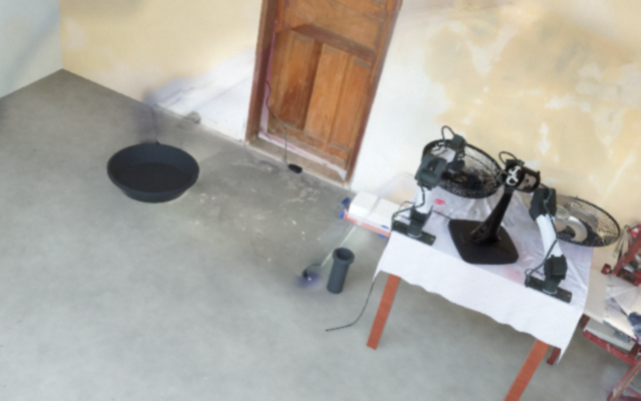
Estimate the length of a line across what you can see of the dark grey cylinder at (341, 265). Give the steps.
Physical size ≈ 27.3 cm
Edges: (336, 293), (345, 247)
Size in pixels = sqrt((345 - 336)^2 + (293 - 247)^2) = 47 px
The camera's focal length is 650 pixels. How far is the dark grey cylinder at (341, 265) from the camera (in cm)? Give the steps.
Depth = focal length * physical size / size in pixels = 650 * 27.3 / 47 = 377.6 cm
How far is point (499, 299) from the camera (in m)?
2.876
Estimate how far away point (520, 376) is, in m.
3.092
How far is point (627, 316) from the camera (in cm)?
331.4
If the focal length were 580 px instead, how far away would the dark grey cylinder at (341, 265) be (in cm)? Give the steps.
Depth = focal length * physical size / size in pixels = 580 * 27.3 / 47 = 336.9 cm
